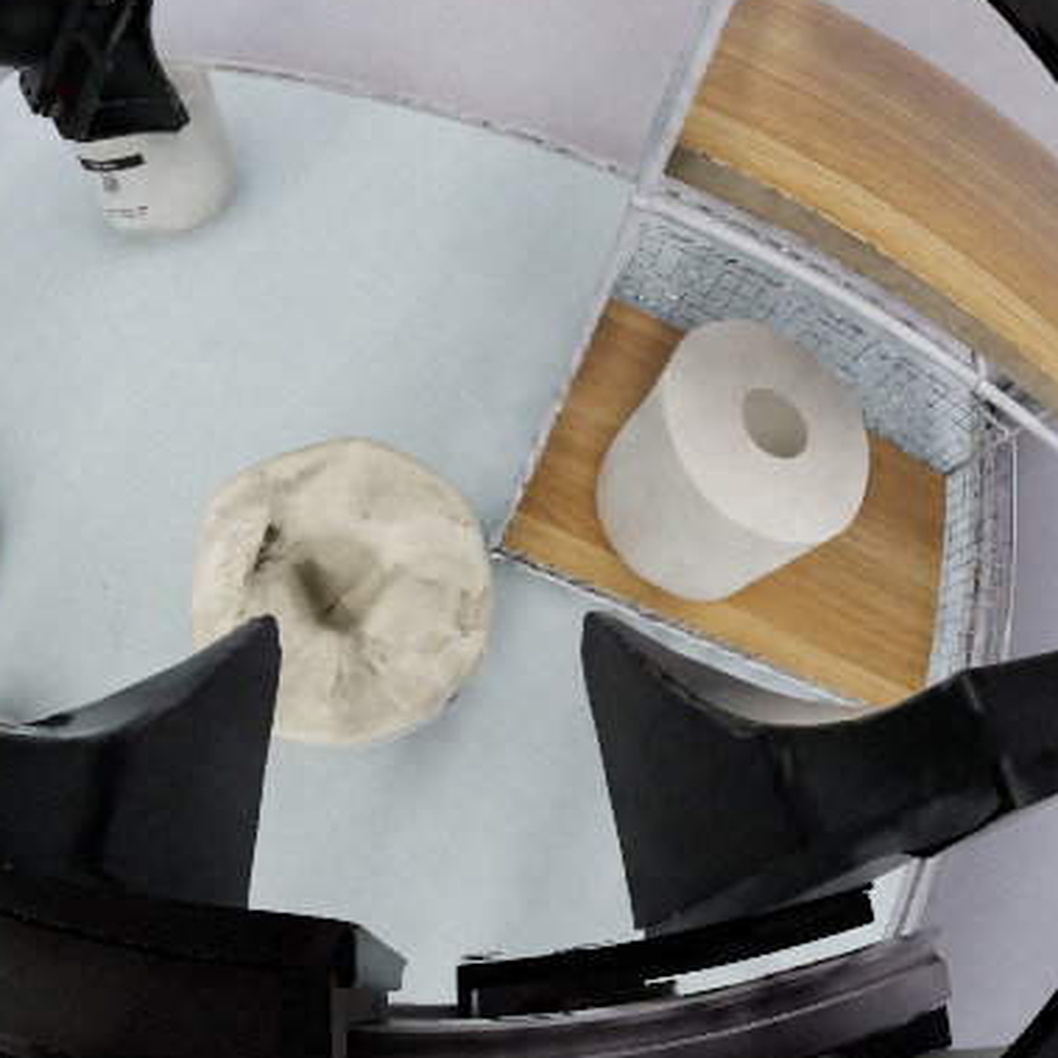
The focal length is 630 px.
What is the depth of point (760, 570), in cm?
27.5
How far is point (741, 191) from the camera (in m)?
0.11
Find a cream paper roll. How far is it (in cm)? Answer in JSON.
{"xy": [361, 582], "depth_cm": 23.8}
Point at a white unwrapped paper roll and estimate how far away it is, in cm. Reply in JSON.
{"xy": [688, 470], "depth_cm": 24.1}
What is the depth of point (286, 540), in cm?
21.3
